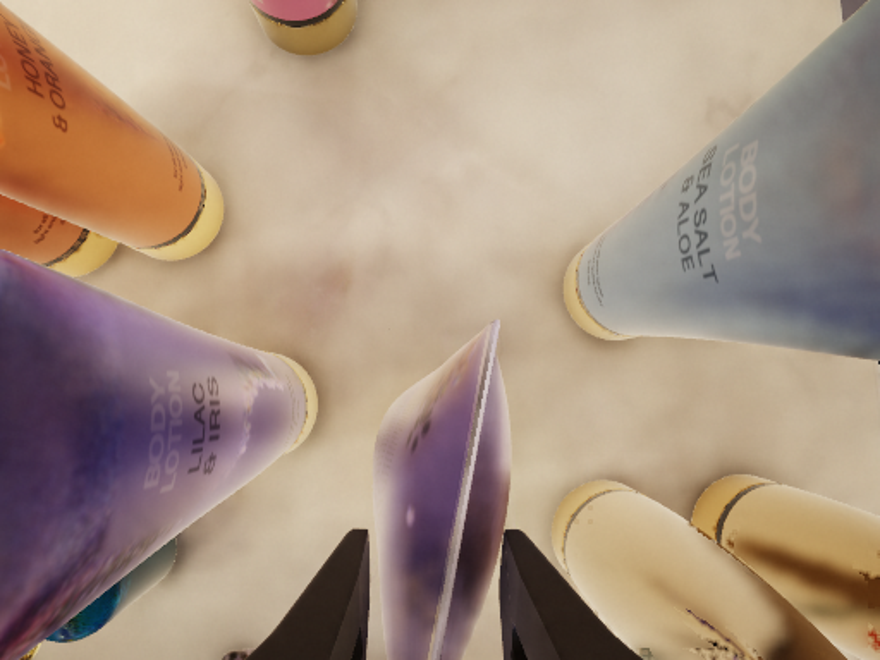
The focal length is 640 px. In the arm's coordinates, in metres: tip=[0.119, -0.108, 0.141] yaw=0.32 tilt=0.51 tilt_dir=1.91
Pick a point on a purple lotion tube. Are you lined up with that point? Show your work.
Purple lotion tube: at (456, 440)
Where the gripper would land: (430, 447)
Gap right in the picture ≈ 0.003 m
Gap up in the picture ≈ 0.020 m
Picture right, in the arm's axes = (cos(yaw), sin(yaw)) = (cos(0.32), sin(0.32)) = (0.949, 0.315)
Picture up, in the arm's axes = (-sin(yaw), cos(yaw)) = (-0.315, 0.949)
Move = gap right * picture right + gap up * picture up = 0.003 * (0.949, 0.315) + 0.020 * (-0.315, 0.949) = (-0.003, 0.020) m
Goal = tip + move = (0.119, -0.108) + (-0.003, 0.020) = (0.116, -0.088) m
Distance to move = sqrt((-0.003)^2 + 0.020^2) = 0.02022 m
Lined up (within 0.02 m)? 0.02022 >= 0.02, so no
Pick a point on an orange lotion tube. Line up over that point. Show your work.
Orange lotion tube: at (73, 141)
Where the gripper would land: (430, 447)
Gap right in the picture ≈ -0.101 m
Gap up in the picture ≈ 0.095 m
Picture right, in the arm's axes = (cos(yaw), sin(yaw)) = (cos(0.32), sin(0.32)) = (0.949, 0.315)
Picture up, in the arm's axes = (-sin(yaw), cos(yaw)) = (-0.315, 0.949)
Move = gap right * picture right + gap up * picture up = -0.101 * (0.949, 0.315) + 0.095 * (-0.315, 0.949) = (-0.126, 0.058) m
Goal = tip + move = (0.119, -0.108) + (-0.126, 0.058) = (-0.007, -0.050) m
Distance to move = sqrt((-0.126)^2 + 0.058^2) = 0.139 m
Lined up before the move (within 0.02 m)? 0.139 >= 0.02, so no
